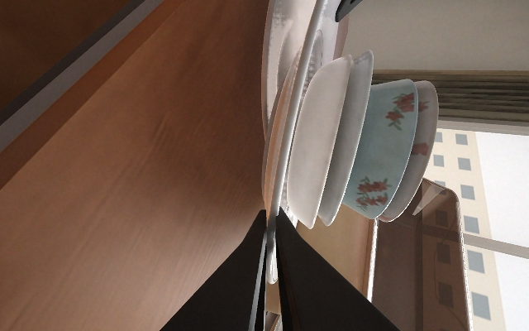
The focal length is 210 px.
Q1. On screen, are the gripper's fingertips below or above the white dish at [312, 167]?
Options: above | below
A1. below

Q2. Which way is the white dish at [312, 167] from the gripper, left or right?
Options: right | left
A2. right

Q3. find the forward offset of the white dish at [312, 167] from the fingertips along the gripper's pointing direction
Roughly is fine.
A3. 1 inch

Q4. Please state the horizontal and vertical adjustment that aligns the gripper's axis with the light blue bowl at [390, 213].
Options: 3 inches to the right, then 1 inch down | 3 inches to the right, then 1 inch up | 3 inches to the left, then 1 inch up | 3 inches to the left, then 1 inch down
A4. 3 inches to the right, then 1 inch down

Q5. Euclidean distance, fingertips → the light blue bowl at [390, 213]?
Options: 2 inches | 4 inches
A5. 4 inches

